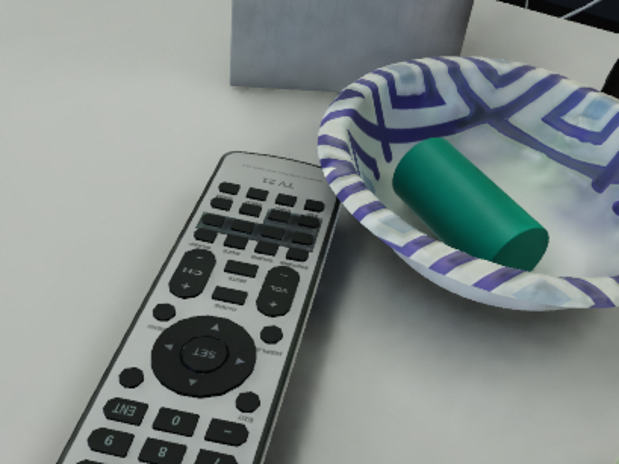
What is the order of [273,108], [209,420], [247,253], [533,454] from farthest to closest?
[273,108]
[247,253]
[533,454]
[209,420]

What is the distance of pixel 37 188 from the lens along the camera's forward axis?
0.295m

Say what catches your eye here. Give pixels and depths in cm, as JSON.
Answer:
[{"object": "remote control", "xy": [248, 248], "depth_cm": 24.9}, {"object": "green cylinder", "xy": [495, 216], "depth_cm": 25.9}]

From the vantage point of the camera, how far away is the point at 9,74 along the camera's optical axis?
0.355 metres

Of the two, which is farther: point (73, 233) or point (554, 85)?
point (554, 85)

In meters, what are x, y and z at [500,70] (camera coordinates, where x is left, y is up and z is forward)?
(-0.083, 0.070, 0.326)

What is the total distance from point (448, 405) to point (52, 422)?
4.71 inches

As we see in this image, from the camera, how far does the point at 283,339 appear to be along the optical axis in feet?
0.723

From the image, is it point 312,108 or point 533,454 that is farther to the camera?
point 312,108

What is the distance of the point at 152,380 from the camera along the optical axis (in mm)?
206

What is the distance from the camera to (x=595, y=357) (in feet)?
0.833

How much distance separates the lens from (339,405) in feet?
0.752

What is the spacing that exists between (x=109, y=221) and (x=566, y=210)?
186 millimetres

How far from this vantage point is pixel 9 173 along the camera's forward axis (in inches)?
11.85

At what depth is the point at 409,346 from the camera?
25.0 cm

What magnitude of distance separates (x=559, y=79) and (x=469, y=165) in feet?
0.251

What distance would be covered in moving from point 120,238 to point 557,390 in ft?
0.537

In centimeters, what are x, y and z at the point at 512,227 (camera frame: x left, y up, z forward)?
(-7.0, 0.2, 25.4)
